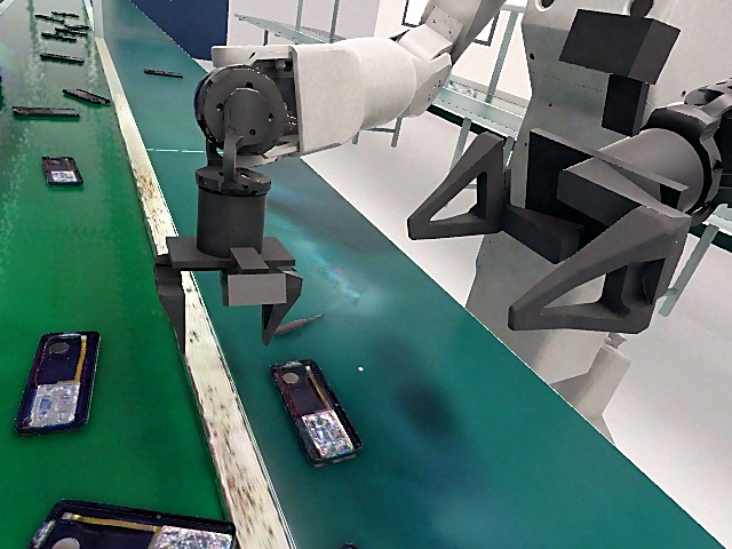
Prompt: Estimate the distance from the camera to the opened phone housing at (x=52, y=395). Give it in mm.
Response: 453

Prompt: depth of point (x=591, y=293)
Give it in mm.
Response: 648

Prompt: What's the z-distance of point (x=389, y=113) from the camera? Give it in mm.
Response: 585

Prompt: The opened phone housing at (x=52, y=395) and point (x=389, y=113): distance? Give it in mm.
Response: 461

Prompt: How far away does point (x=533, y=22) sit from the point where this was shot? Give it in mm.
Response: 578

